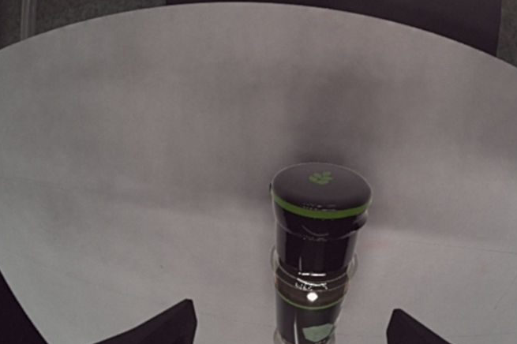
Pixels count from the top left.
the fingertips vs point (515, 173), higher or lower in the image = Lower.
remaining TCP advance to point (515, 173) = 5 cm.
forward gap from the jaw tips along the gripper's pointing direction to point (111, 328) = 8 cm.
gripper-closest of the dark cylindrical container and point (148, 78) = The dark cylindrical container.
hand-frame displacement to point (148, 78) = 7 cm to the left; 9 cm up; 5 cm forward.
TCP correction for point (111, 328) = 19 cm to the left; 12 cm down.
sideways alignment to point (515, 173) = 12 cm to the right.
